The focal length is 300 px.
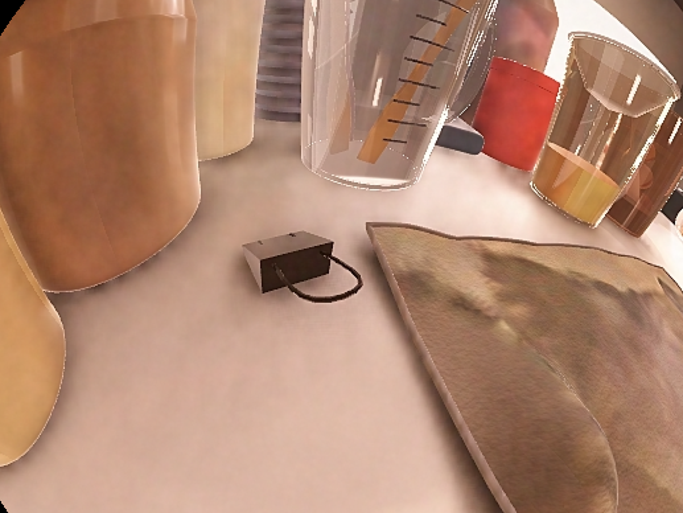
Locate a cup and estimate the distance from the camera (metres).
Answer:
(611, 91), 0.119 metres

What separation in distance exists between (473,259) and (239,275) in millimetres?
91

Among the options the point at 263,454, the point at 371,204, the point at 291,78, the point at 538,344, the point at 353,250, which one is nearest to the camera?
the point at 263,454

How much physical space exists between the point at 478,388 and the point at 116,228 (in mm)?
117

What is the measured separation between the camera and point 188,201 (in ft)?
0.35

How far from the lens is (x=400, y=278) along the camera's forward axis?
0.318 ft

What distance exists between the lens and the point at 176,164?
0.297ft

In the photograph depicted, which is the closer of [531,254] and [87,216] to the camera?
[87,216]

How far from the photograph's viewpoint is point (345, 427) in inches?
2.46

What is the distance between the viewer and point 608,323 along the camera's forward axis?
9.3 centimetres

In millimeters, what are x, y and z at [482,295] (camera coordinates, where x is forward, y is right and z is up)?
(97, 51, -14)

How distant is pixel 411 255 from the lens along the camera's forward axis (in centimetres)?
10.5

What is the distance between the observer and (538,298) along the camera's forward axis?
100 millimetres

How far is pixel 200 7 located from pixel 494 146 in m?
0.27

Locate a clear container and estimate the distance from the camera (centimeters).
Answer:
(395,39), 9.7 centimeters

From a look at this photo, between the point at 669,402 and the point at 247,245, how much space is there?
0.636 feet

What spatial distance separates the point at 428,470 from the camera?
0.181 feet

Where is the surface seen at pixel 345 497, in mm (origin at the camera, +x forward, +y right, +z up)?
(49, 0, -52)

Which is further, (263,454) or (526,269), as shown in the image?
(526,269)
